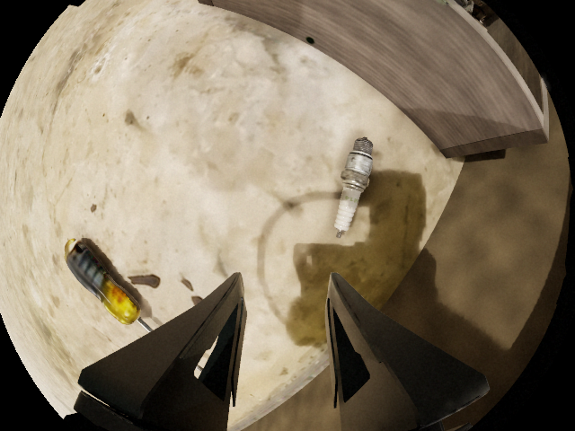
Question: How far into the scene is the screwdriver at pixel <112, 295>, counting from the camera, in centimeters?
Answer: 13.6 cm

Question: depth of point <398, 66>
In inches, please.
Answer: 4.2 in

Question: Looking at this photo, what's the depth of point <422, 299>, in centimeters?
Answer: 13.8 cm

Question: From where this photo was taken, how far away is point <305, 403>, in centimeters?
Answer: 16.3 cm

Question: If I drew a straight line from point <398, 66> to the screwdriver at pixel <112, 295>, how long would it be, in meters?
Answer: 0.302 m

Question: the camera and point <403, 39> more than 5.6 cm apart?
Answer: yes

